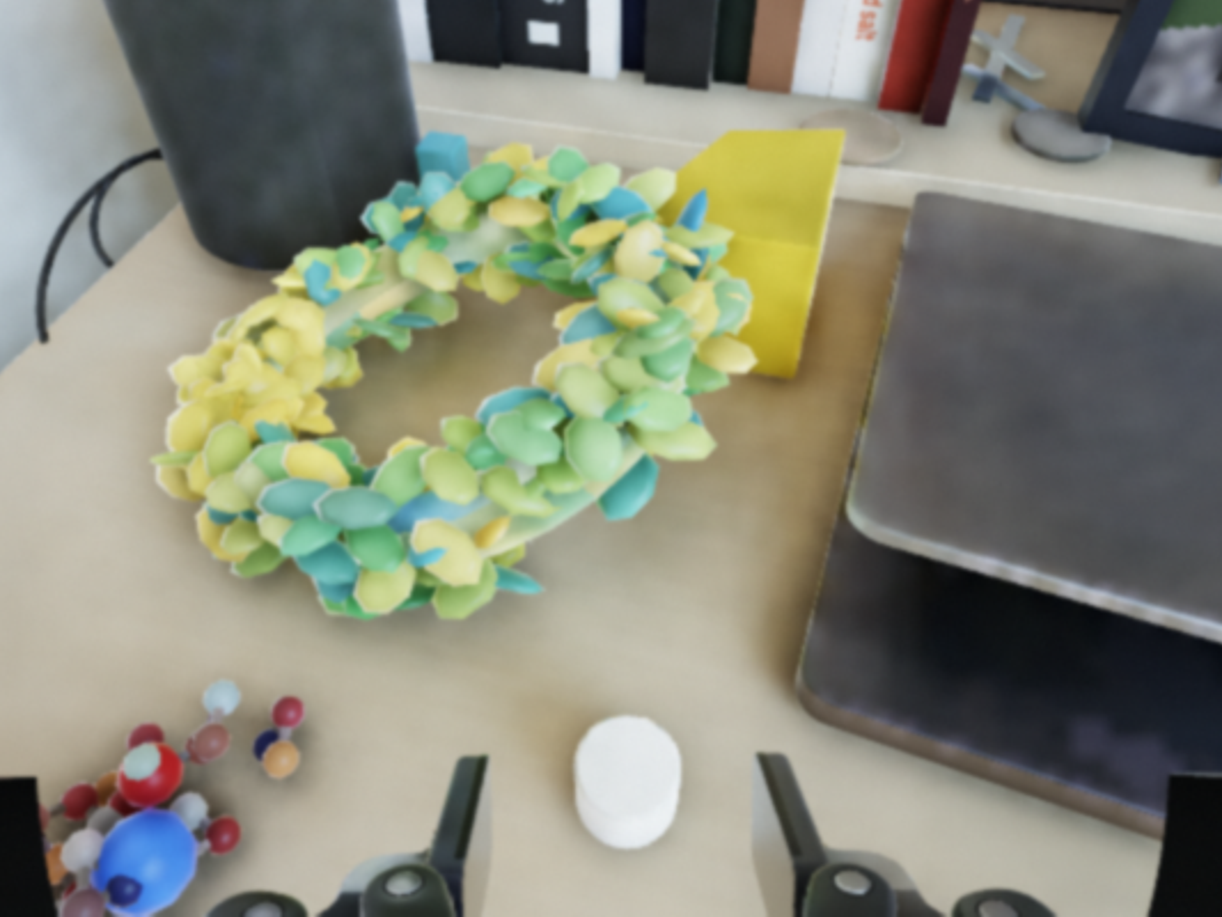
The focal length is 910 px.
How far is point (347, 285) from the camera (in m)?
0.309
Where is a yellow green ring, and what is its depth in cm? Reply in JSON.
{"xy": [528, 439], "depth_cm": 23.4}
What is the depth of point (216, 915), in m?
0.123
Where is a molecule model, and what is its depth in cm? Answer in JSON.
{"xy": [122, 842], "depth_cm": 20.5}
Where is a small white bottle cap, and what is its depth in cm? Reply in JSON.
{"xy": [636, 782], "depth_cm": 21.8}
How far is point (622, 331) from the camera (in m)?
0.250
